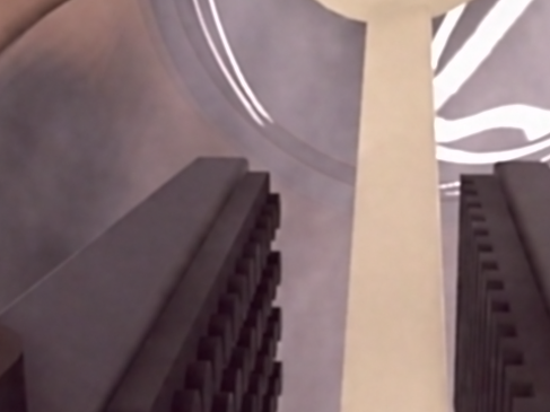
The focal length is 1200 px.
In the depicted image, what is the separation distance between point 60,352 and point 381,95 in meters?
0.068

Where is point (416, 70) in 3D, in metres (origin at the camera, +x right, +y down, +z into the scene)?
(0.014, -0.014, 0.122)

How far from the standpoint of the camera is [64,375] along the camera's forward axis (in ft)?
0.184

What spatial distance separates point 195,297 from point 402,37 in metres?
0.061

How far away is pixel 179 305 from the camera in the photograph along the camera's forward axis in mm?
69

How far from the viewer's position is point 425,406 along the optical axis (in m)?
0.106

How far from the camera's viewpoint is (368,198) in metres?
0.117

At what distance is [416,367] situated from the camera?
4.25 inches

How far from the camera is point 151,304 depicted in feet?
0.218

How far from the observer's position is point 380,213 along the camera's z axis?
0.379 feet

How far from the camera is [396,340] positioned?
110mm

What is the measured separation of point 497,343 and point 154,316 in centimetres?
1.9

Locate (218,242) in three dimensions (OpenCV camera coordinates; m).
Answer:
(-0.004, 0.002, 0.082)

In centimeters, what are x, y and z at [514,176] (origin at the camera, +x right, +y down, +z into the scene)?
(2.0, -0.2, 9.7)

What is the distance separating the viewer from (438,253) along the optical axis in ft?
0.370
